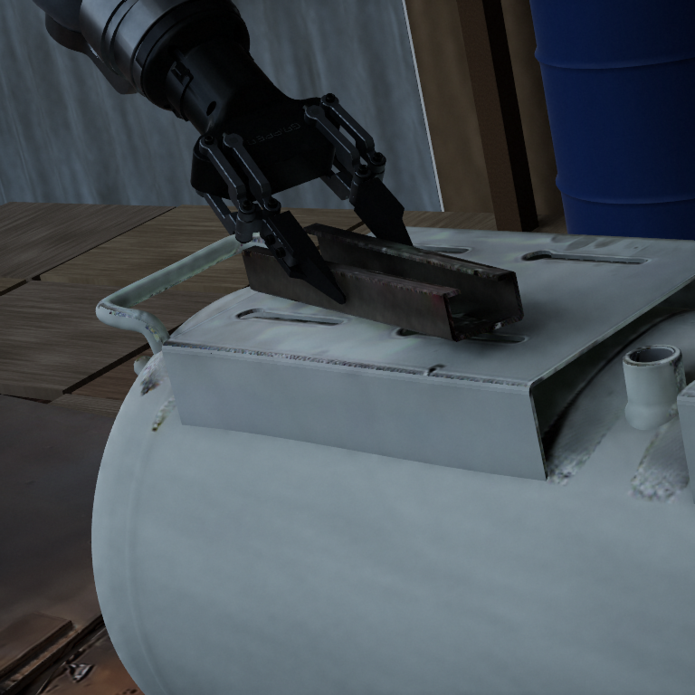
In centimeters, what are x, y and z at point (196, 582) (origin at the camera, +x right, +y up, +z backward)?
(-8.1, -12.6, -99.1)

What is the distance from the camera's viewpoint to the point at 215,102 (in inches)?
39.37

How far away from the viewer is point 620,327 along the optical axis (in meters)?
0.878

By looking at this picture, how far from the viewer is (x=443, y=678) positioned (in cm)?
87.4

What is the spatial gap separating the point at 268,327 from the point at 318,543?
0.425 feet

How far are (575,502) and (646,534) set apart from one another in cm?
4.2

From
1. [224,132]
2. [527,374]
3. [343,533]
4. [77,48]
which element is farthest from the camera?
[77,48]

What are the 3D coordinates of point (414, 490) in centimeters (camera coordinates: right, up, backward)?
(3.3, -6.9, -89.4)

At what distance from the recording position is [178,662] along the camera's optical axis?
1026 millimetres

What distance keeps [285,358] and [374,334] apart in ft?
0.154

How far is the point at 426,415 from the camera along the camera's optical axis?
0.882m

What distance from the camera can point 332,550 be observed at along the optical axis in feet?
3.020

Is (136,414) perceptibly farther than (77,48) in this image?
No

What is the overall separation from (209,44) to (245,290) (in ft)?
0.518

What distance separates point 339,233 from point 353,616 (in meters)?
0.220

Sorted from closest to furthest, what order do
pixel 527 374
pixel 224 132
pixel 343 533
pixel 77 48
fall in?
pixel 527 374
pixel 343 533
pixel 224 132
pixel 77 48

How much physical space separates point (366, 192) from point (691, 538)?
0.288 meters

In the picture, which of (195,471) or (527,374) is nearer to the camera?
(527,374)

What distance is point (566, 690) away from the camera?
0.822 m

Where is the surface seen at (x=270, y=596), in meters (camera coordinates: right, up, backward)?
(-0.040, -0.129, -0.951)

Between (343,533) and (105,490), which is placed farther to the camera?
(105,490)

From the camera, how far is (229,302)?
1.086 m

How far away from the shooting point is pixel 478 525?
2.827ft
